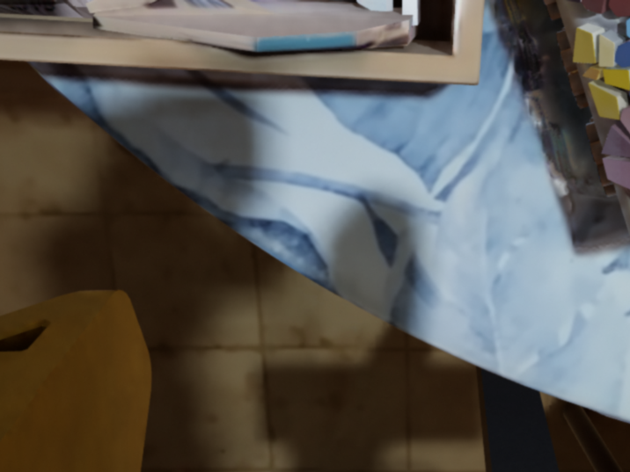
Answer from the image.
Q1. What is the depth value of pixel (233,42)?
a. 28.5 cm
b. 42.7 cm
A1. a.

Q2. how far r the fingers from pixel (569,1)
a. 15.3 cm
b. 6.4 cm
c. 23.6 cm
d. 9.9 cm
A2. c.

Q3. Would the tool's pointing direction hit within 4.8 cm of pixel (233,42)?
a. Yes
b. No
A3. b.

Q4. left/right distance from the fingertips to pixel (520,59)
a. right 3.0 cm
b. left 3.0 cm
A4. a.

Q5. How far should I advance the hand so its fingertips are level with pixel (520,59)?
a. 53.6 cm
b. 27.0 cm
A5. b.

